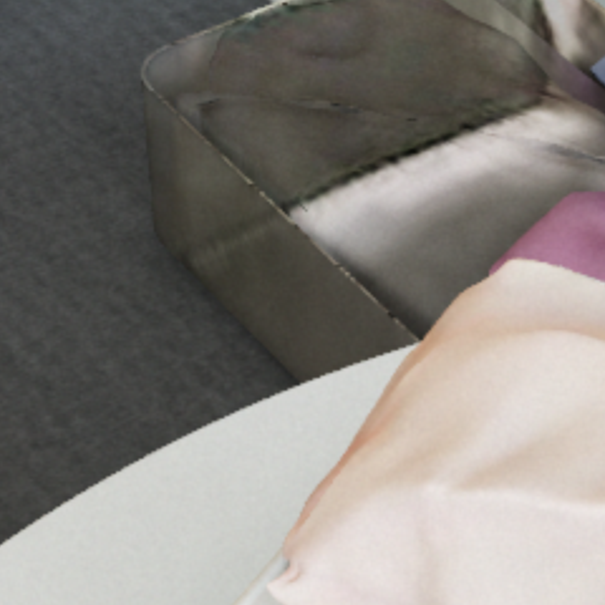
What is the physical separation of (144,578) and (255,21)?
132.9 centimetres

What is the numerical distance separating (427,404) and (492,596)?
7.3cm

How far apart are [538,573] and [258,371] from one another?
145.9cm

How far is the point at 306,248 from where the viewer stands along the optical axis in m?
1.98

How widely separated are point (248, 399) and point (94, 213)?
0.30 m

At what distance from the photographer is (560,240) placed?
1852 millimetres

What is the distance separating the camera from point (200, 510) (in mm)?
951

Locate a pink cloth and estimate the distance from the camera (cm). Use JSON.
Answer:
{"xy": [538, 550], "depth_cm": 66.0}

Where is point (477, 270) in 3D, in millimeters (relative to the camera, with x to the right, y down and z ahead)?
(137, -25, 1905)

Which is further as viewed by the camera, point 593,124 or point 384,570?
point 593,124

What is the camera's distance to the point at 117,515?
0.95 m

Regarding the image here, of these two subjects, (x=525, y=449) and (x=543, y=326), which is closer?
(x=525, y=449)

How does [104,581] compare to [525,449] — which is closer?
[525,449]

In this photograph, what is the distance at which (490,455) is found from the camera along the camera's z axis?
67.7 cm

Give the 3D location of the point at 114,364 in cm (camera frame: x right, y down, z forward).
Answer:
(-16.3, 5.3, 212.7)

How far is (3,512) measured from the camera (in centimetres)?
199.3

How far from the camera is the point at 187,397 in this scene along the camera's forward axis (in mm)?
2092

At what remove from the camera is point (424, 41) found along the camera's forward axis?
7.046ft
